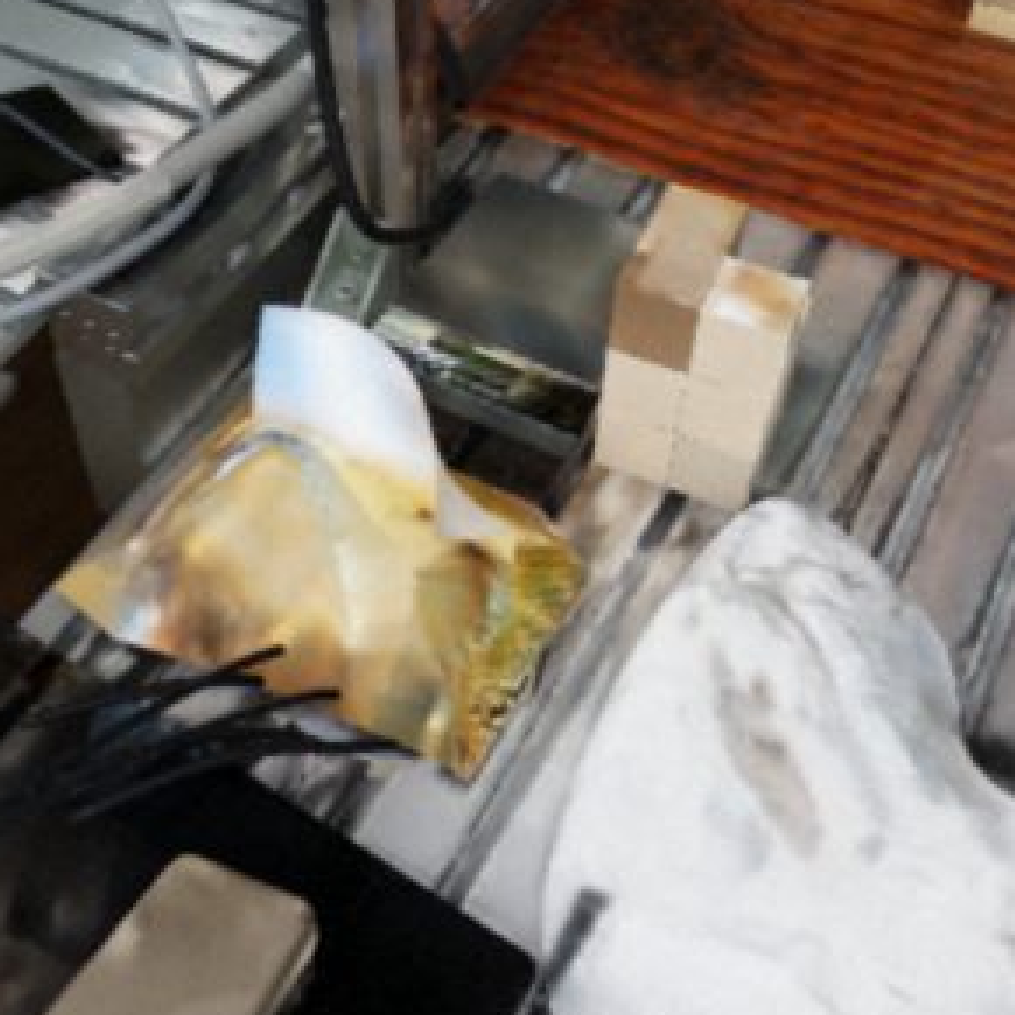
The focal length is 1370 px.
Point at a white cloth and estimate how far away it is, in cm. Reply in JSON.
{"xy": [782, 691], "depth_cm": 44.9}
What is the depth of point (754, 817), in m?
0.423
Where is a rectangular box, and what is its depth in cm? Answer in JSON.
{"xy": [211, 988], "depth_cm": 35.9}
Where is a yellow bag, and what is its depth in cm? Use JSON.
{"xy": [215, 551], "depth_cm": 45.9}
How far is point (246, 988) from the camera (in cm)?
35.9
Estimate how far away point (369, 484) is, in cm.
46.4
